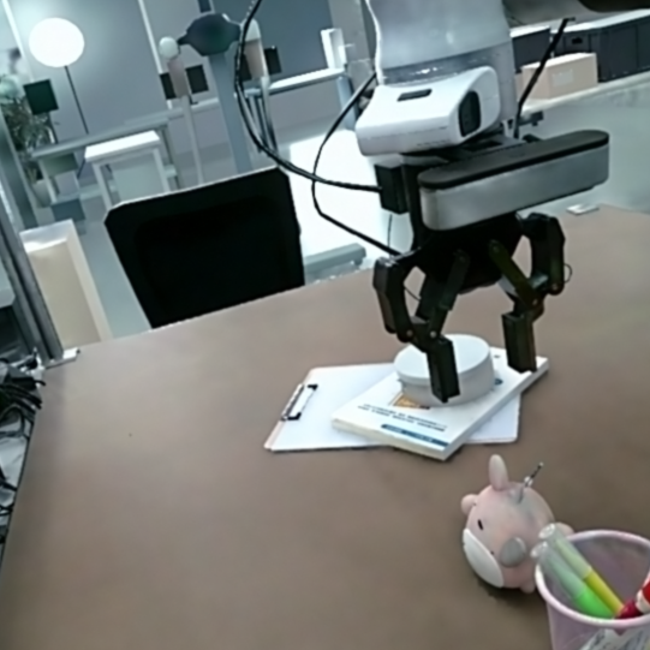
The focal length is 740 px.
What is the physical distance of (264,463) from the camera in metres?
0.886

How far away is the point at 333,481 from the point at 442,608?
236 mm

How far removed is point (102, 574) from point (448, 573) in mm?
354

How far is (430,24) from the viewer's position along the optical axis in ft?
1.481

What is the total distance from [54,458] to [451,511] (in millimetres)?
577

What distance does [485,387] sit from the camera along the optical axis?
0.889 m

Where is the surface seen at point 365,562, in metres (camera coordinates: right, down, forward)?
(0.038, 0.222, 0.683)

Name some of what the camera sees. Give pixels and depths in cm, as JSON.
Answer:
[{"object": "green highlighter", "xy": [570, 588], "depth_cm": 48.8}, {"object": "white book", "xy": [375, 415], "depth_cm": 89.6}, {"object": "pink plush toy", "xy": [494, 543], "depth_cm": 58.2}]

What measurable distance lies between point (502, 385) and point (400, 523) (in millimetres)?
260

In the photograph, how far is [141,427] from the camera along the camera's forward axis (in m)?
1.048

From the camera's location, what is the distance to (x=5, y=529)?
2.807 feet

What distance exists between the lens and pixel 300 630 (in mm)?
619

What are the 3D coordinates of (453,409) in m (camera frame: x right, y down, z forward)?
(0.152, 0.100, 0.876)

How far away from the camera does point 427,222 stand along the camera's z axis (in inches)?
17.30

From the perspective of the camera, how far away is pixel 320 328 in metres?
1.260

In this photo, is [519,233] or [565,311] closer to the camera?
[519,233]

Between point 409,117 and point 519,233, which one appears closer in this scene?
point 409,117

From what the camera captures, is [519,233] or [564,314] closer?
[519,233]
